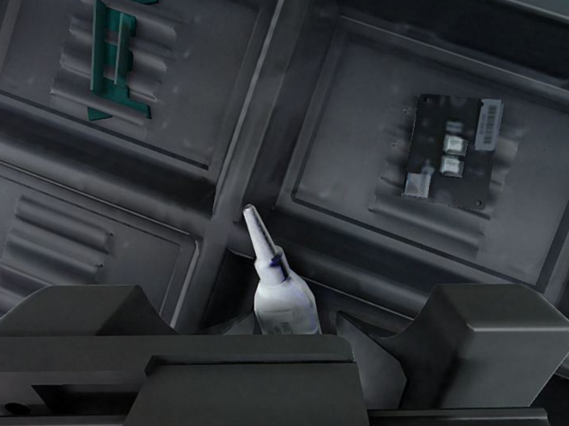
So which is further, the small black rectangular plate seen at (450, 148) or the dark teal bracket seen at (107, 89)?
The more distant is the dark teal bracket.
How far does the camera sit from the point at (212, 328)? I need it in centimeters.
It's about 10.8 centimeters away.
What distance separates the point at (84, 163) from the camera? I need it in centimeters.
Estimated at 15.5 centimeters.
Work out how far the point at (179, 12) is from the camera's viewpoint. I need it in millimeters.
It's roughly 171 millimeters from the lens.
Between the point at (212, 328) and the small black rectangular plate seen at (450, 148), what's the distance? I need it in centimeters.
I'd say 15.7 centimeters.
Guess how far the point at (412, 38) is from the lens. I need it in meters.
0.145 meters, roughly.
